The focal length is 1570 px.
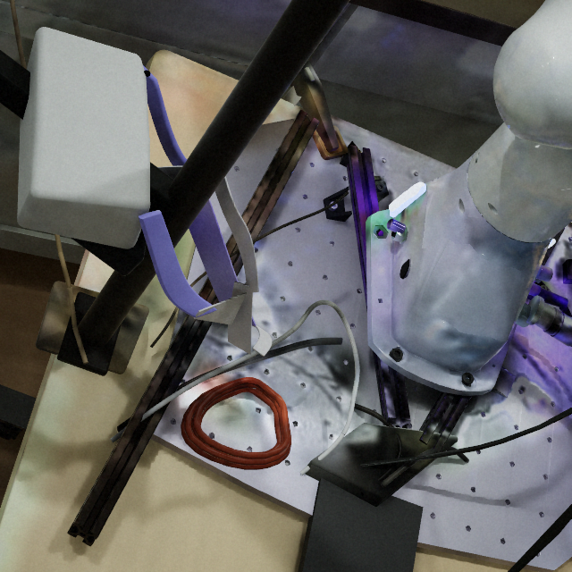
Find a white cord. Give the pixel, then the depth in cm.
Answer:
[349,412], 146.2 cm

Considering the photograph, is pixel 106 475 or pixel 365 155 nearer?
pixel 106 475

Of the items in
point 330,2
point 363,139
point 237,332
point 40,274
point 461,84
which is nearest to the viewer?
point 330,2

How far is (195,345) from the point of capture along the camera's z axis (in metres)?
1.447

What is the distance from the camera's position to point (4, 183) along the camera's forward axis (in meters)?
2.186

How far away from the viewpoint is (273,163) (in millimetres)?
1571

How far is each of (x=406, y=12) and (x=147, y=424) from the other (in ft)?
2.116

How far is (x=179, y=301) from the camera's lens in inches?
48.72

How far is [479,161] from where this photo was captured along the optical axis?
1454mm

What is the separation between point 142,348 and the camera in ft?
4.813

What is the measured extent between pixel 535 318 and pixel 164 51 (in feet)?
1.544

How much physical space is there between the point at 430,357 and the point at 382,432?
0.293ft

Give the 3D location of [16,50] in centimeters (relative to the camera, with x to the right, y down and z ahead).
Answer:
(-32.7, -28.6, 190.6)

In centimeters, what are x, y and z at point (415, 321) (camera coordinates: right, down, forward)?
(12.3, 3.4, 149.5)

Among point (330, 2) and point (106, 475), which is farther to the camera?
point (106, 475)

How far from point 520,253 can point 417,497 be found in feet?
0.828

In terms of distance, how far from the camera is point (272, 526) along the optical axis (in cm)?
144.0

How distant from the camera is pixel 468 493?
1524mm

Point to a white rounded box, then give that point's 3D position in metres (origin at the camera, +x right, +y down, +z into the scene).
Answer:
(101, 119), at (-0.139, -0.125, 1.179)
